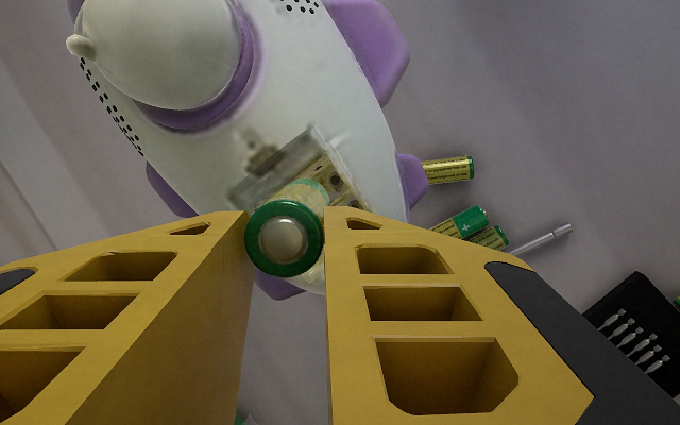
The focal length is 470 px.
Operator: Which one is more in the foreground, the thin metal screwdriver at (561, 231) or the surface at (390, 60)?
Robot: The surface at (390, 60) is closer to the camera.
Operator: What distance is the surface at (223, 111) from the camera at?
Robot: Roughly 5.5 inches from the viewpoint.
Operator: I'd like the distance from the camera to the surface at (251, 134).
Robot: Its depth is about 5.5 inches.
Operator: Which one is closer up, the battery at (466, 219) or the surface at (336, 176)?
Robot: The surface at (336, 176) is closest.
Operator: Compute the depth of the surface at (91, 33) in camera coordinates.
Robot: Depth: 4.3 inches.
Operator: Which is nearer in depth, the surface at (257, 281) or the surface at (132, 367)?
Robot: Closer: the surface at (132, 367)
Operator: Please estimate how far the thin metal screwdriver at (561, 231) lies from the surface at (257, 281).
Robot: approx 6.9 inches
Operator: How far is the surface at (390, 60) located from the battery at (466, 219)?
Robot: My estimate is 4.5 inches.
